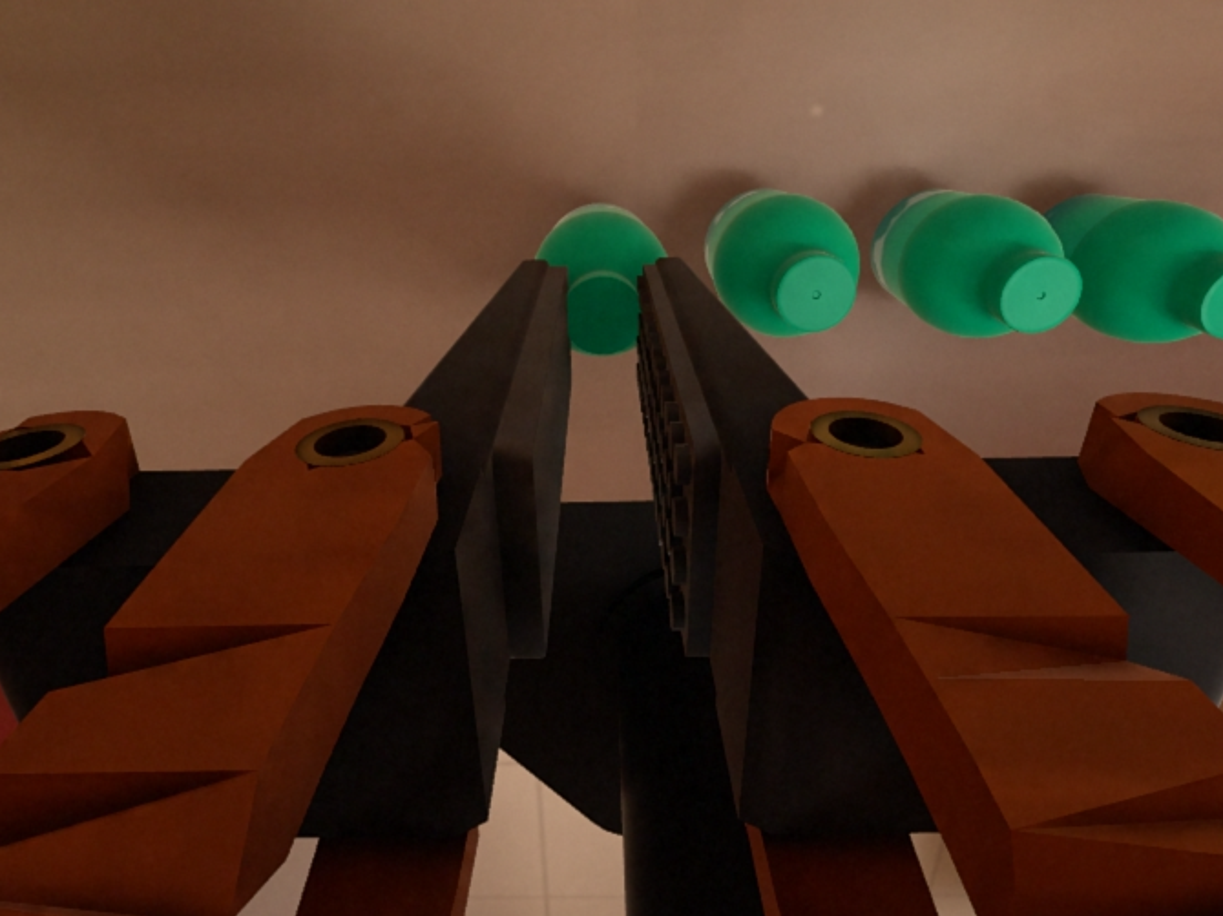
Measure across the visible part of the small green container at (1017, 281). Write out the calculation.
Physical span ≈ 2.5 cm
Edge pixels: (976, 193), (976, 337)
Apparent span = 337 - 193 = 144 px
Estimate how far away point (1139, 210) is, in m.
0.119
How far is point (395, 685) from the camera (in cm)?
3.9
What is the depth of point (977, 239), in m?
0.112
